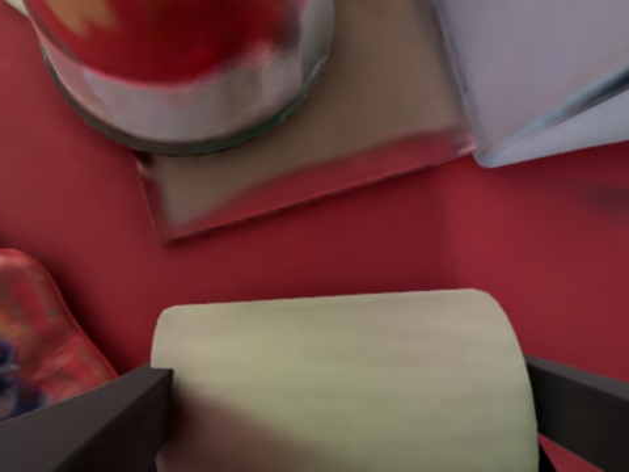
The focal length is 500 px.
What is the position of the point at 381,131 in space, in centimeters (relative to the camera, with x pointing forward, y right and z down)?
(12.3, 1.6, -2.5)

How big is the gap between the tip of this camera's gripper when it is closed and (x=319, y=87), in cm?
6.9

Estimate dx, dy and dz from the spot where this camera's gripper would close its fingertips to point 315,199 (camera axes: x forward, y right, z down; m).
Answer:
(0.022, -0.004, -0.036)

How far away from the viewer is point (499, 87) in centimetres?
11.1

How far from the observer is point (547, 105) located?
98 millimetres

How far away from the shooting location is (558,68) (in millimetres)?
94

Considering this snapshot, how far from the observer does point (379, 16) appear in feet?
0.42

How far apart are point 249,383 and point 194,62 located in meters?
0.06

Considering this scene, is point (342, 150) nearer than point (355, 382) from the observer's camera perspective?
No

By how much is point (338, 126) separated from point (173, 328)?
0.224 ft

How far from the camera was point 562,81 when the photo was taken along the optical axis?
9.3 cm

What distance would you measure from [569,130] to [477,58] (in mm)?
26

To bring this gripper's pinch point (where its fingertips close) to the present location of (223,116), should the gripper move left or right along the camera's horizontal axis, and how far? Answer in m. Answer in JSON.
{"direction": "left", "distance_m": 0.024}

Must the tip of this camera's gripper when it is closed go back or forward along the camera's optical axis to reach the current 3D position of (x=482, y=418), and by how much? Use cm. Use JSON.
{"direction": "back", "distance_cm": 2.6}

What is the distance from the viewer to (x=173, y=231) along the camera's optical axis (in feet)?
0.37

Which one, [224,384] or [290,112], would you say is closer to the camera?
[224,384]

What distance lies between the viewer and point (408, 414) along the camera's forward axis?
0.07 m

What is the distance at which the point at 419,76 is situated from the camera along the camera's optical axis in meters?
0.13

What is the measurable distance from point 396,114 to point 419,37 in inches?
0.88

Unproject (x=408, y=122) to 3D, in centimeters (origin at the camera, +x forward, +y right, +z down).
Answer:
(12.4, 2.3, -2.8)

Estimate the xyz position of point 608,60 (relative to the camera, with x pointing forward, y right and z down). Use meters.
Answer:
(0.083, 0.046, -0.028)

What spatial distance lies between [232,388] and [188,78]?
5.8 centimetres

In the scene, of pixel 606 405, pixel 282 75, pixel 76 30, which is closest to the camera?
pixel 606 405

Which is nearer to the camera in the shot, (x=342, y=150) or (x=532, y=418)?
(x=532, y=418)

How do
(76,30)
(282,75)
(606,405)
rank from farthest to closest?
(282,75) → (76,30) → (606,405)

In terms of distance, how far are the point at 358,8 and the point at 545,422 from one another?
0.342 ft

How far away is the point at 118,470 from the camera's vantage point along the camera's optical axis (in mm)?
49
